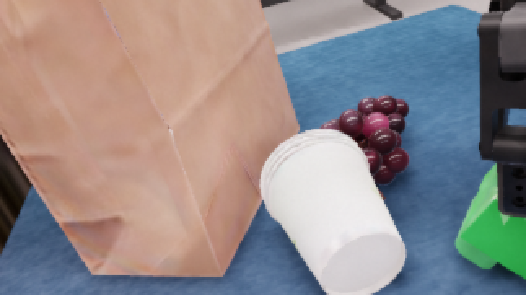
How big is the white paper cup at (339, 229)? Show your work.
Real size ≈ 10.2 cm
Endpoints: (298, 146), (371, 293)
Size in pixels = √((371 - 298)² + (293 - 146)²) = 164 px
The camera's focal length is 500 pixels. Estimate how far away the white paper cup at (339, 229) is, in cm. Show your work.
Distance = focal length · real size / size in pixels = 500 · 10.2 / 164 = 31.1 cm
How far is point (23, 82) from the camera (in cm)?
29.3
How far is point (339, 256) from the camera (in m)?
0.279
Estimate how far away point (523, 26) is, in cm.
17.5
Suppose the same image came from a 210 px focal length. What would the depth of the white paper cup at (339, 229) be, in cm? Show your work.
Distance = focal length · real size / size in pixels = 210 · 10.2 / 164 = 13.1 cm
